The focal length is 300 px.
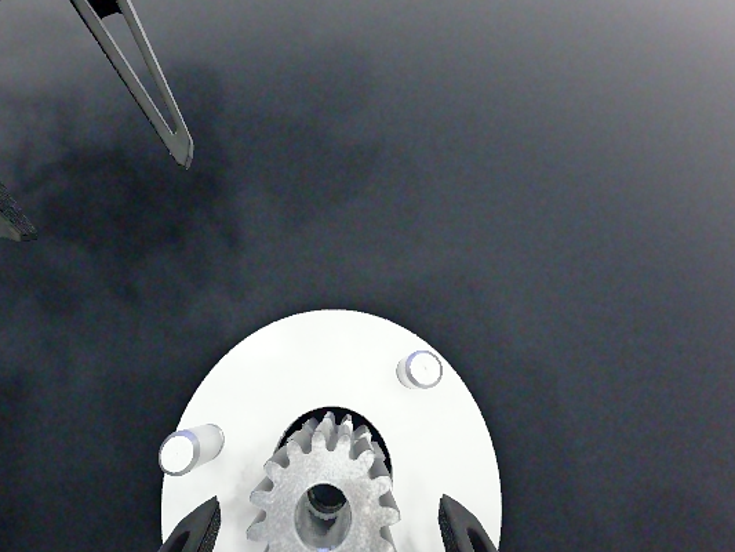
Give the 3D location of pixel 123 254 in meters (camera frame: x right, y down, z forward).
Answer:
(-0.136, -0.012, 0.156)

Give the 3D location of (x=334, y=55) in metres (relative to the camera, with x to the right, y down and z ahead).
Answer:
(-0.026, -0.162, 0.221)

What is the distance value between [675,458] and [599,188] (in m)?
0.141

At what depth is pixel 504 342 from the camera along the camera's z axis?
0.156 metres

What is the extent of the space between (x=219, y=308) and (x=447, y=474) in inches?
5.05

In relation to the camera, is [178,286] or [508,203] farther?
[508,203]

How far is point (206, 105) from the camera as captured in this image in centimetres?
19.7

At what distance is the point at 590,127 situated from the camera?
0.210 m

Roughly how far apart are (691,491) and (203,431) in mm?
203

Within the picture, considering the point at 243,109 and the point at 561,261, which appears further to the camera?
the point at 243,109

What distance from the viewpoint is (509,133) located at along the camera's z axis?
8.06 inches

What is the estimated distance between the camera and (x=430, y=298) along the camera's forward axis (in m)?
0.161

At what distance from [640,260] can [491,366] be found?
10.6cm

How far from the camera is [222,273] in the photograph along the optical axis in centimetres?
15.7

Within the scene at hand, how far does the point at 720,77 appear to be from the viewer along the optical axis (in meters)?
0.234

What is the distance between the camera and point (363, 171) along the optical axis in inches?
7.34

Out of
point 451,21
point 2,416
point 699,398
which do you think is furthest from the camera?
point 451,21

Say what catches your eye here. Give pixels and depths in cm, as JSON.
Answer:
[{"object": "silver gear", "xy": [294, 533], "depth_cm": 8.0}]
